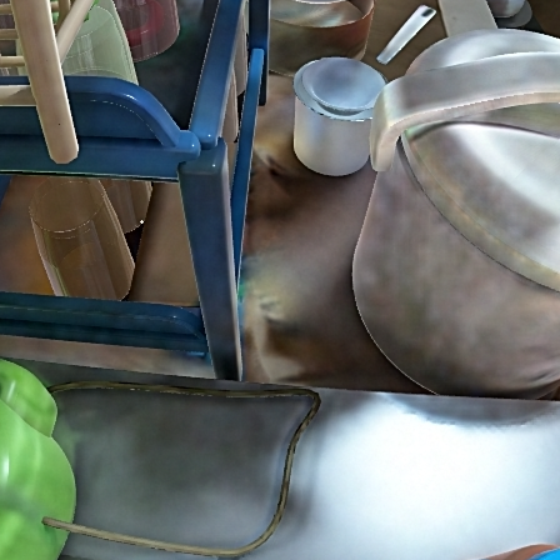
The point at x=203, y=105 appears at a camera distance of 27.4 cm.
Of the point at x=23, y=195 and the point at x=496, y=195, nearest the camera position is the point at x=496, y=195.
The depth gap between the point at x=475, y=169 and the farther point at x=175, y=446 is 6.4 cm.
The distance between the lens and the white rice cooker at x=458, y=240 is 35.3 cm.
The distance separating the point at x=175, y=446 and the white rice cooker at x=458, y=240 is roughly 23.5 cm.
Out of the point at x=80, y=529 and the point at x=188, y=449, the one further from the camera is the point at x=188, y=449.
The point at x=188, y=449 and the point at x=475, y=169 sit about 26.5 cm from each other.
